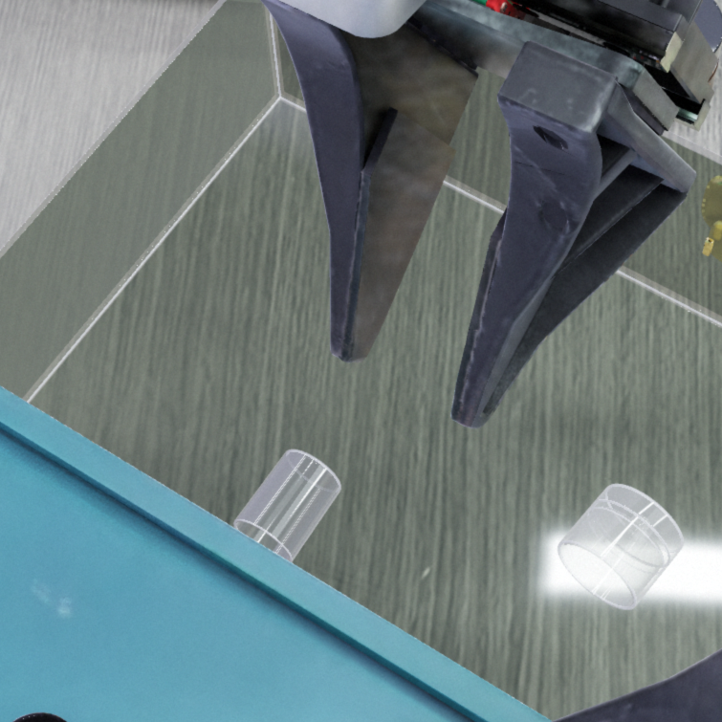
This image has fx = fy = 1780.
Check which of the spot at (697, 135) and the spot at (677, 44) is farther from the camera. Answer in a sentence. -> Of the spot at (697, 135) and the spot at (677, 44), the camera is farther from the spot at (697, 135).
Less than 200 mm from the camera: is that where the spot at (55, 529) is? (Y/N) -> N
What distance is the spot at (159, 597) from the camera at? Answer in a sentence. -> From the viewpoint of this photo, the spot at (159, 597) is 410 mm away.
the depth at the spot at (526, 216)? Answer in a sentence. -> From the lens, the spot at (526, 216) is about 376 mm away.
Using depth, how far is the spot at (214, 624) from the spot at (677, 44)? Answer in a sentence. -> The actual distance between the spot at (214, 624) and the spot at (677, 44) is close to 167 mm.
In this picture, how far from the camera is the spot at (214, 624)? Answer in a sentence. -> The camera sees the spot at (214, 624) at a depth of 407 mm.
